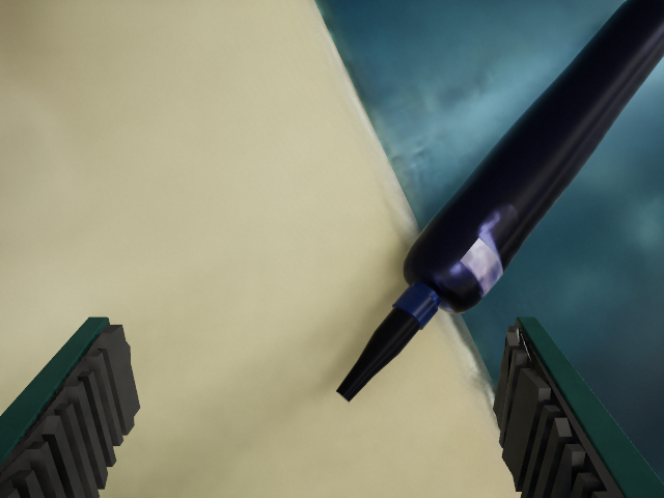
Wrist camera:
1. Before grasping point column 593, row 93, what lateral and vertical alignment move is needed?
12.4 centimetres to the right / 3.5 centimetres up
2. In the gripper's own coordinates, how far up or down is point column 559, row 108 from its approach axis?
3.0 centimetres up
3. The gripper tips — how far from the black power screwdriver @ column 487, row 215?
12.4 centimetres
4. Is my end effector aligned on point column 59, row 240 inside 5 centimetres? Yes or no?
no
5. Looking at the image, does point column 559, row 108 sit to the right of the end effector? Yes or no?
yes
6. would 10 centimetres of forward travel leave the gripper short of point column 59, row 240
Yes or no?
no
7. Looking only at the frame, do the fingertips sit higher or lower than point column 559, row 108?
lower
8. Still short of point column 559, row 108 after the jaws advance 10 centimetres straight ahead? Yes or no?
yes
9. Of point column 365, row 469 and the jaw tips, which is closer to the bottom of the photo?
point column 365, row 469
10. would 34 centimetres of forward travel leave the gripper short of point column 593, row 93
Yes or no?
no
